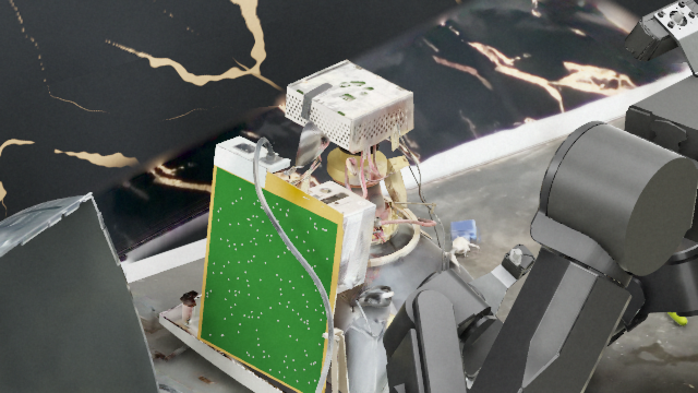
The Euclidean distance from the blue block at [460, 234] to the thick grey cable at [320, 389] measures 0.59 metres.
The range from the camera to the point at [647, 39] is 2.64 metres.
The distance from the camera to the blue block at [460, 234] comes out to 3.45 metres.
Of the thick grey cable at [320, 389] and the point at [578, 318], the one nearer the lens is the point at [578, 318].
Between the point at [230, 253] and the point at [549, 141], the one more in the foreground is the point at [230, 253].
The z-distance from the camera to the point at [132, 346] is 2.92 metres.
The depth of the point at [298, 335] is 2.98 metres.
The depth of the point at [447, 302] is 2.67 metres.
